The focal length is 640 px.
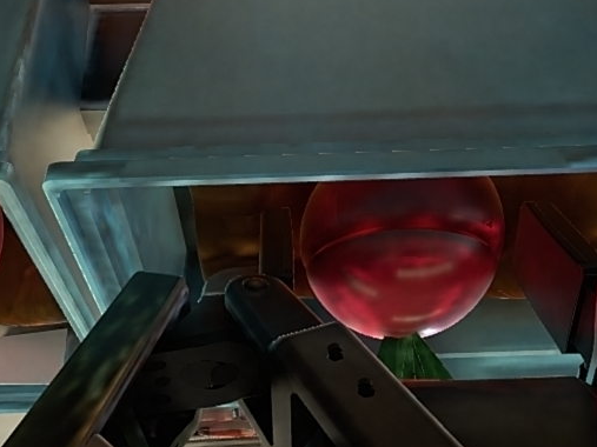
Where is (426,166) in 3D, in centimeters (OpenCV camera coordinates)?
(2.1, -0.9, 10.9)

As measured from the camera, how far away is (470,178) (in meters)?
0.152

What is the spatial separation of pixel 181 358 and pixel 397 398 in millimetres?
45

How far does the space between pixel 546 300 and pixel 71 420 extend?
0.356ft

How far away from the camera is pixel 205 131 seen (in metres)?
0.122

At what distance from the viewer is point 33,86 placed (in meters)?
0.143

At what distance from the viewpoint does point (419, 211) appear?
14.5 centimetres

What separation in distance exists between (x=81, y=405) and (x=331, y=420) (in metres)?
0.034

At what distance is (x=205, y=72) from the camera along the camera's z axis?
134 millimetres

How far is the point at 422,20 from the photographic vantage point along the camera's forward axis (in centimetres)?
14.7

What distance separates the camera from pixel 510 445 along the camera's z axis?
86mm

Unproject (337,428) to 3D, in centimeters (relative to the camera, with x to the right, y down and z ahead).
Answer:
(0.5, 2.7, 8.2)

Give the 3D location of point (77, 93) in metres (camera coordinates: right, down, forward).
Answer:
(-0.062, -0.036, 0.184)

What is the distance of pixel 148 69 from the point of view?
135 millimetres

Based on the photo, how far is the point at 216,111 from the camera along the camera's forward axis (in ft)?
0.412
